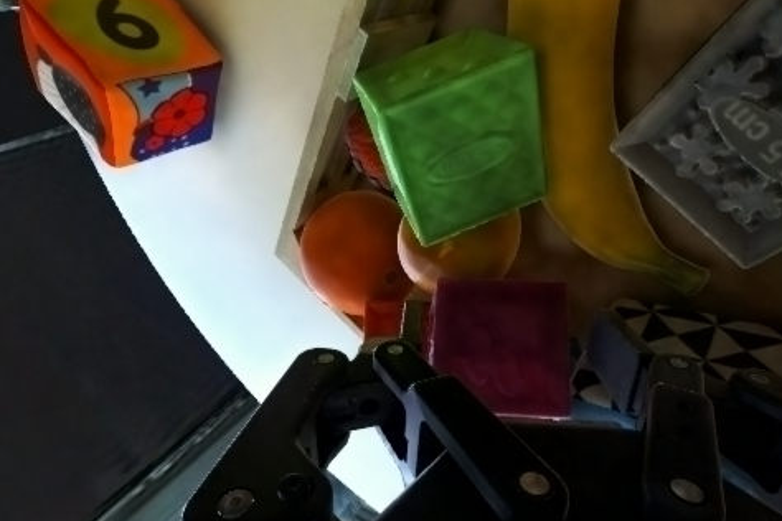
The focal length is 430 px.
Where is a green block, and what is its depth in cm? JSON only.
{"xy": [457, 91], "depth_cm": 13.7}
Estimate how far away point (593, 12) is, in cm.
13.3
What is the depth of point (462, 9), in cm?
18.2
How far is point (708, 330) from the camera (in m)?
0.18
